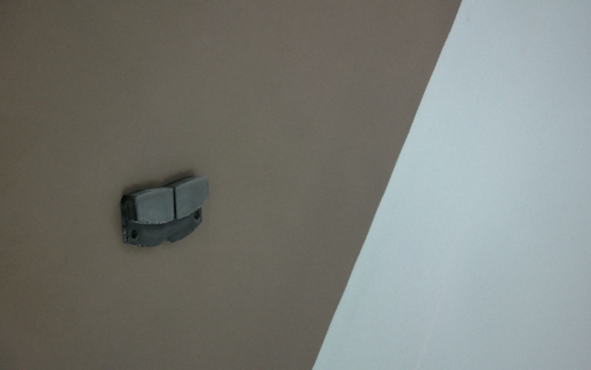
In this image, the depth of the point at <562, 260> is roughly 1.89 m.
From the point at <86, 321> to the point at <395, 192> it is 0.42 m.
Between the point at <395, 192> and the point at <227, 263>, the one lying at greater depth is the point at <395, 192>.
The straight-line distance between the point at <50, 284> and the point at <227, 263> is 0.20 m.
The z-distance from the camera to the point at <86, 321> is 1.25 m.
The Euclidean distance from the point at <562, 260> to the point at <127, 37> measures 0.75 m.
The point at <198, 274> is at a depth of 1.35 m.
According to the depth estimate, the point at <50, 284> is 1.22 m from the camera.
